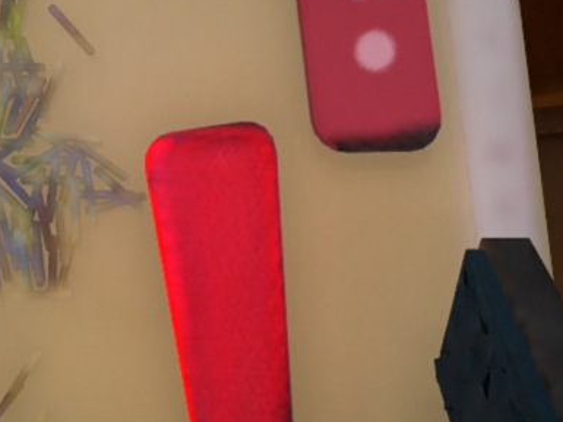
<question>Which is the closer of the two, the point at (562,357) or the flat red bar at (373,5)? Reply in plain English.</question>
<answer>The nearer one is the point at (562,357).</answer>
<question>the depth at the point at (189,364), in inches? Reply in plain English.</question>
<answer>Maybe 5.5 in.</answer>
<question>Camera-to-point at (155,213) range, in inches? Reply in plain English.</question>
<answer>Somewhere near 5.4 in.</answer>
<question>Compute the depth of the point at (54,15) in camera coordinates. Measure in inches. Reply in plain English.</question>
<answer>Looks like 5.7 in.</answer>
